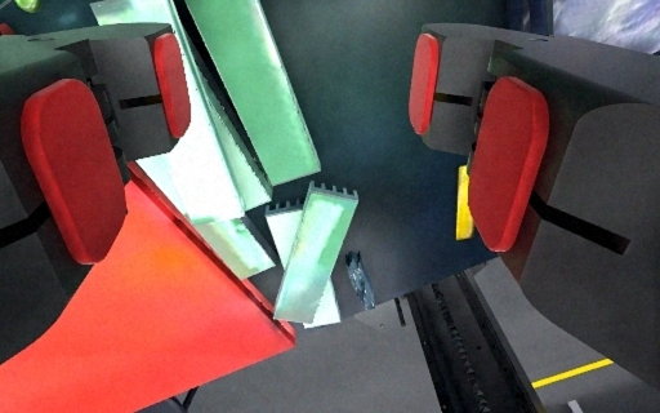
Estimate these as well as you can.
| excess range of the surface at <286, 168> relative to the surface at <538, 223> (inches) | 9.2 |
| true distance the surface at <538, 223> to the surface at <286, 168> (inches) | 9.7 |
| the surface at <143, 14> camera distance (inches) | 8.7 |
